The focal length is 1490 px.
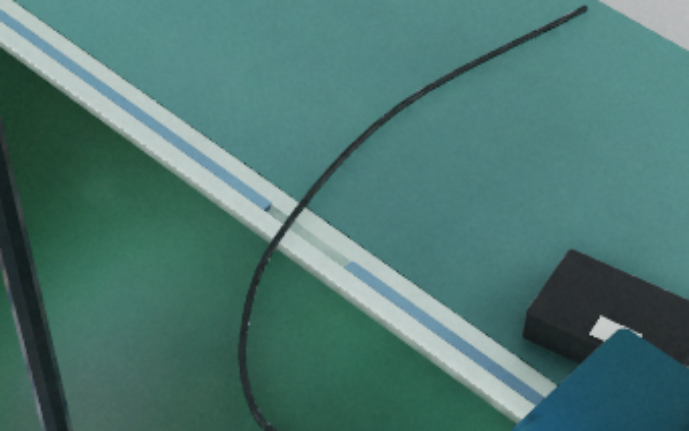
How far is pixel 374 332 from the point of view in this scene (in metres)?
1.011

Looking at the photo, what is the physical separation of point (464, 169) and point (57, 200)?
0.986 ft

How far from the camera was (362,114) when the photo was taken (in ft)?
3.778

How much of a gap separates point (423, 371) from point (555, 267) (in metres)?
0.132

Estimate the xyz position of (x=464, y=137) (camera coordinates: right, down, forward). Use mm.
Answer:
(91, -59, 1138)

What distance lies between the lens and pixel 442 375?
987 mm

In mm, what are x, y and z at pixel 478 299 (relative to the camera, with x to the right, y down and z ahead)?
(93, 58, 1027)

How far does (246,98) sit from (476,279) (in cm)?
24.8

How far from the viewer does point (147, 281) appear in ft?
3.402

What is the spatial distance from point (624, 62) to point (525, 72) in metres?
0.083

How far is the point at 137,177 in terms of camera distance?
3.629 feet

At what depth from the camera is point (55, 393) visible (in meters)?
0.203

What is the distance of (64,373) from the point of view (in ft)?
3.217

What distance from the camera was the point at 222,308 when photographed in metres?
1.022

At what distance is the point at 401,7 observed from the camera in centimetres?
124.2

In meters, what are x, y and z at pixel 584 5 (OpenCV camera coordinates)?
(0.200, -0.175, 1.250)
